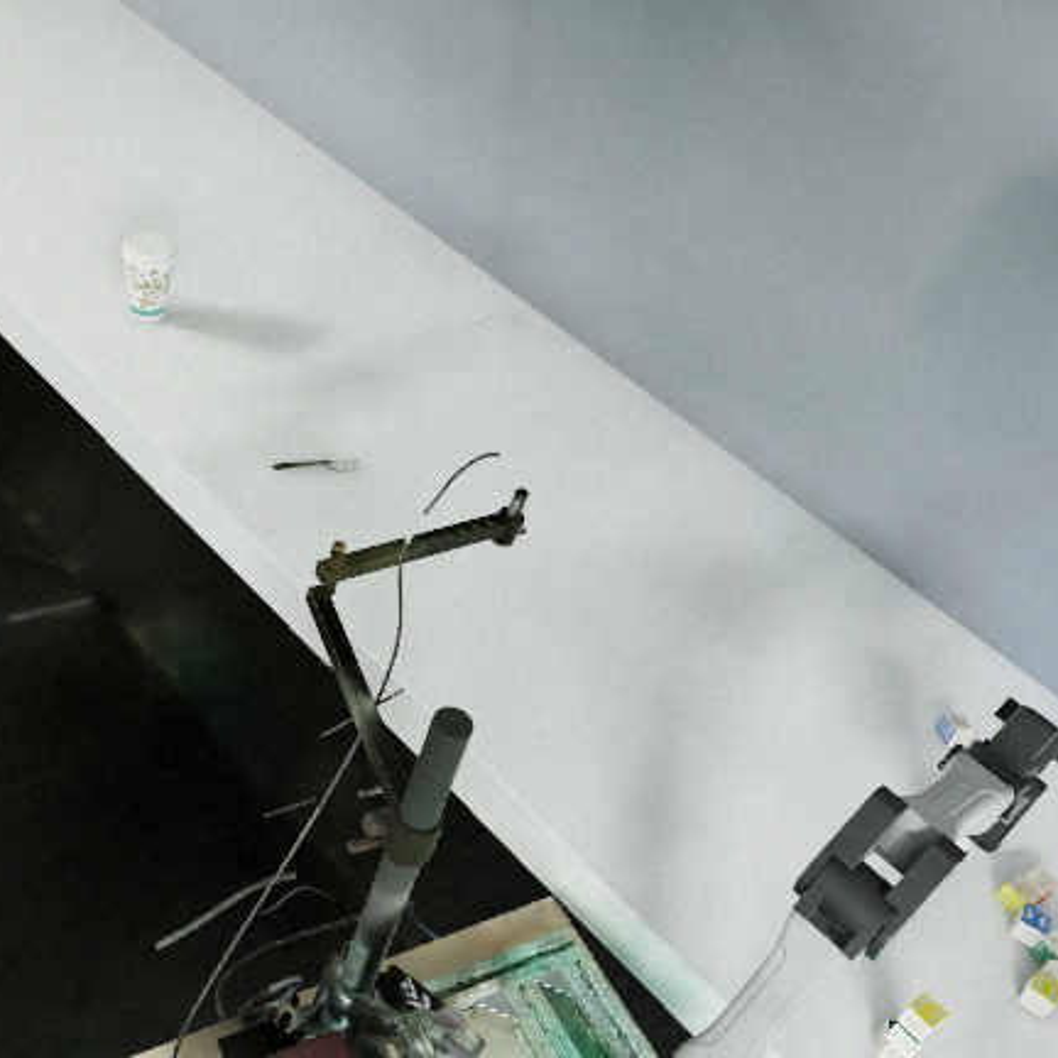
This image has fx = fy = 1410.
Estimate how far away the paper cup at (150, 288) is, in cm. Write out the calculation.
Actual span ≈ 13.5 cm
Endpoints: (150, 233), (150, 320)
Apparent span = 320 - 233 = 87 px
Depth = focal length · actual span / apparent span = 1410 · 13.5 / 87 = 218.8 cm
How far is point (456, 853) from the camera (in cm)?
286.1
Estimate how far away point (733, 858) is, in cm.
164.3
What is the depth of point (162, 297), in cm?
218.9
